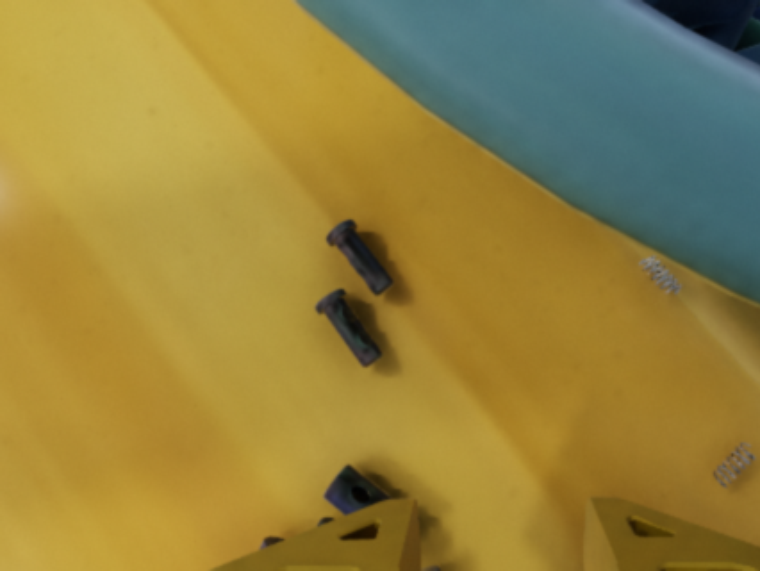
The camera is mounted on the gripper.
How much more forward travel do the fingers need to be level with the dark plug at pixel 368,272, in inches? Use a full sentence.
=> Looking down the gripper's axis, the fingertips are behind the dark plug at pixel 368,272 by 1.9 inches.
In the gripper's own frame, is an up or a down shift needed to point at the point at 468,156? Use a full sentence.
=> In the end effector's frame, pointing straight at the point at 468,156 requires the gripper to move up.
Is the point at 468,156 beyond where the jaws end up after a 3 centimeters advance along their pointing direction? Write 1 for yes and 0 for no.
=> 1
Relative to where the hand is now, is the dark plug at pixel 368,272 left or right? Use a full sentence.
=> For alignment with the dark plug at pixel 368,272, the direction of travel is left.
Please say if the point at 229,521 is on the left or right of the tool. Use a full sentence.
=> Measured against the claw, the point at 229,521 lies left.
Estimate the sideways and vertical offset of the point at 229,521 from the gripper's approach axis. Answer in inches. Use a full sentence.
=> In the end effector's frame, pointing the fingers straight at the point at 229,521 calls for a shift of 2.1 inches left and 1.0 inches down.
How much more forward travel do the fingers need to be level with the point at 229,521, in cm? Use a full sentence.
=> The along-axis distance from the fingertips to the point at 229,521 works out to 2.3 centimeters.
